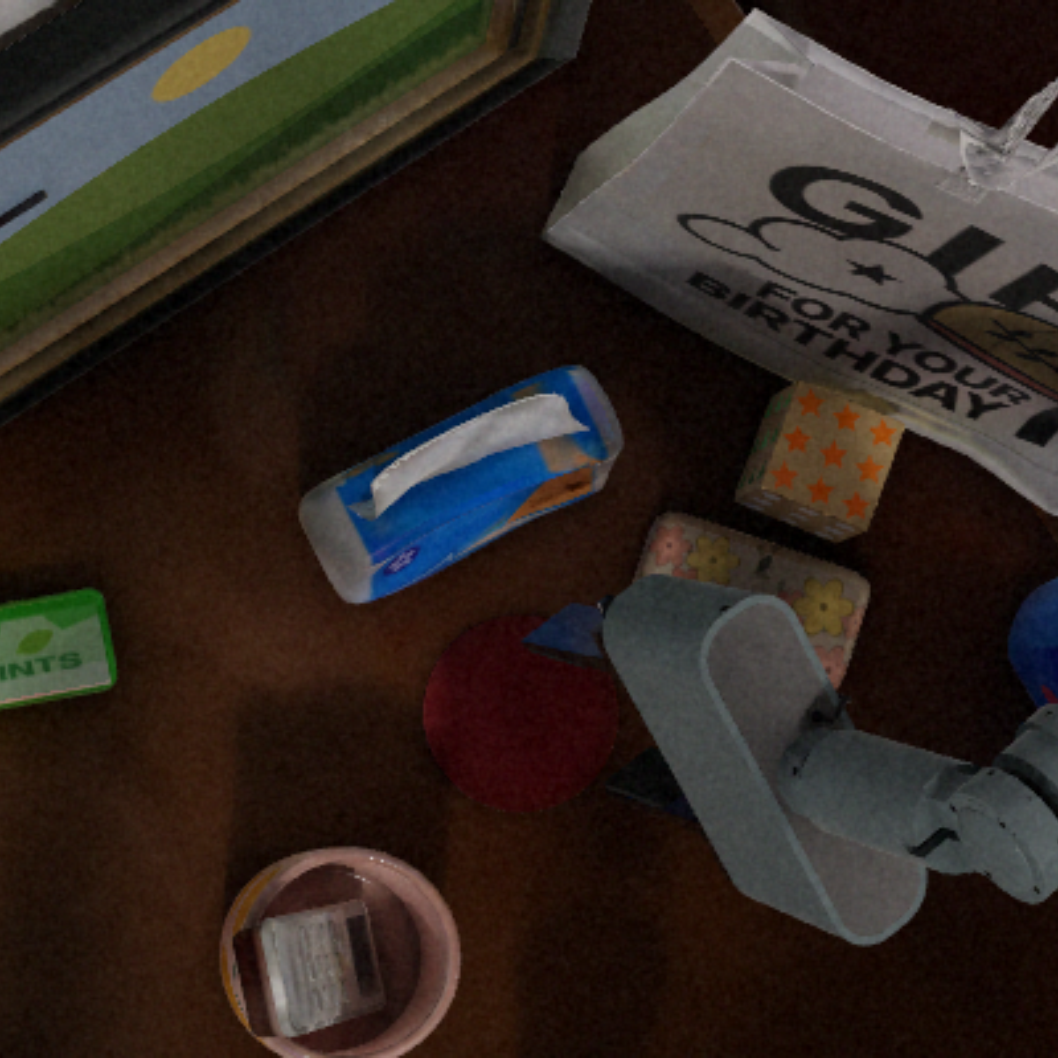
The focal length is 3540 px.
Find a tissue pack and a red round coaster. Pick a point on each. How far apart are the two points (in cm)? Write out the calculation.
Tissue pack: at (511, 482), depth ~ 157.3 cm
Red round coaster: at (482, 686), depth ~ 164.3 cm
Difference across the image ~ 9.5 cm
Depth difference = 164.3 - 157.3 = 7.0 cm
Total distance = sqrt(difference across the image**2 + depth difference**2) = sqrt(9.5**2 + 7.0**2) = 11.8 cm
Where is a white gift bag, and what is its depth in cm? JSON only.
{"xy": [1006, 279], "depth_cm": 145.7}
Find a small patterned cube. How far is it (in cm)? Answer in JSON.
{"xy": [821, 490], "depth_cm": 163.3}
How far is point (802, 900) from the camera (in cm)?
143.5
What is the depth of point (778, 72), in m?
1.35
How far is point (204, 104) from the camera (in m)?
1.45
